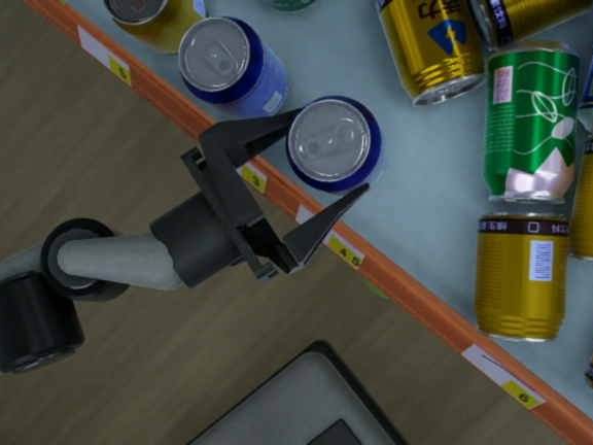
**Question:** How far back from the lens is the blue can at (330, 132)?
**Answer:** 472 millimeters

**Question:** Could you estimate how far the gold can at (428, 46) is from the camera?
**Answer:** 535 millimeters

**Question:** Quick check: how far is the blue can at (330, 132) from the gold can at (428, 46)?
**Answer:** 121 millimeters

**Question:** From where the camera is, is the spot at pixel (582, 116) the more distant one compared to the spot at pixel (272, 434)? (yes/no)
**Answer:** No

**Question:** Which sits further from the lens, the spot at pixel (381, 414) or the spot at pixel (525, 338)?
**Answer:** The spot at pixel (381, 414)

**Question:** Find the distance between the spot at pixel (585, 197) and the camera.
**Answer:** 526 millimeters

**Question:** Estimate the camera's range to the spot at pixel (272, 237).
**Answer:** 525 millimeters

